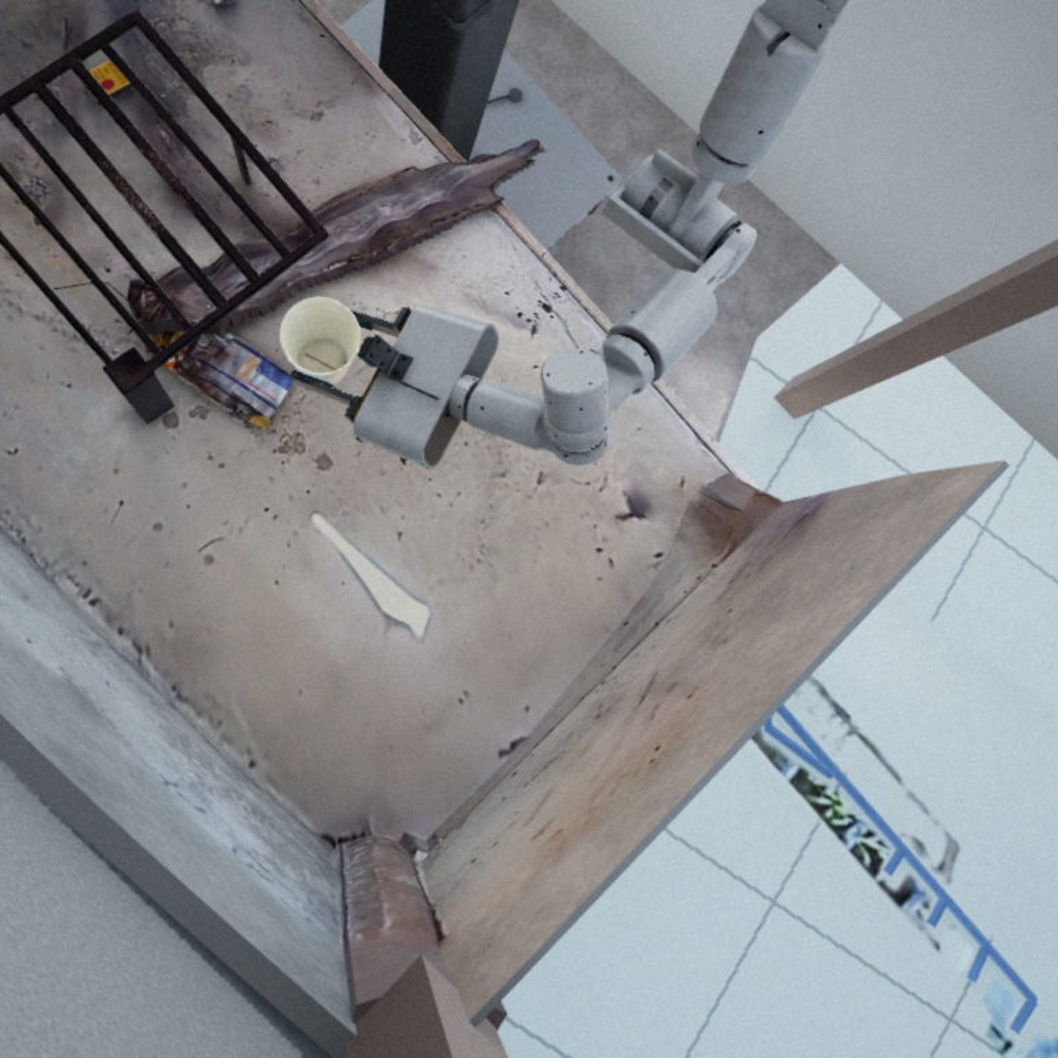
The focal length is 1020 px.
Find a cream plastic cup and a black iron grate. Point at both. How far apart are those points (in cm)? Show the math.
Cream plastic cup: at (324, 324), depth: about 113.7 cm
Black iron grate: at (137, 375), depth: about 106.6 cm
Difference across the image: about 19.6 cm
Depth difference = 113.7 - 106.6 = 7.1 cm
Distance = sqrt(difference across the image^2 + depth difference^2) = sqrt(19.6^2 + 7.1^2) = 20.8 cm
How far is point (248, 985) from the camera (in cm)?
71.4
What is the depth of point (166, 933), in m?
0.666
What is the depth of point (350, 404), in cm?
105.1
